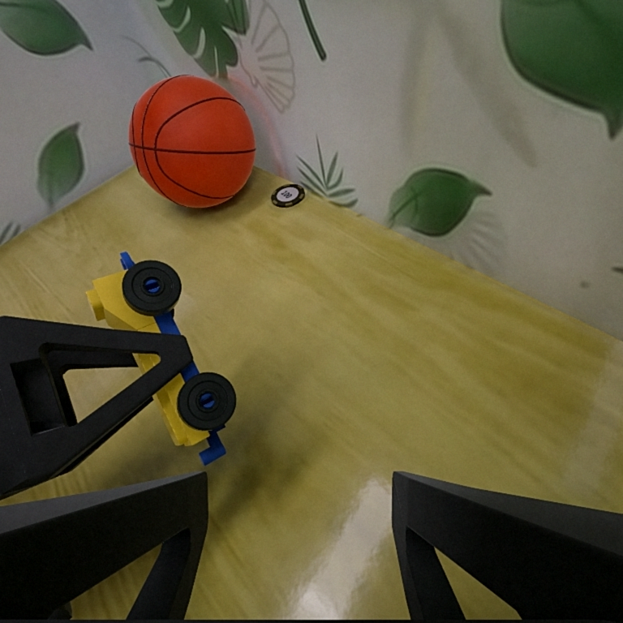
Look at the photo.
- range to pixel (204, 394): 20 centimeters.
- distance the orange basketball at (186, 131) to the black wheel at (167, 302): 25 centimeters.
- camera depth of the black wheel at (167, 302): 20 centimeters.
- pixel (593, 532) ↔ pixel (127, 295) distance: 20 centimeters.
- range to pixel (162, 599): 8 centimeters.
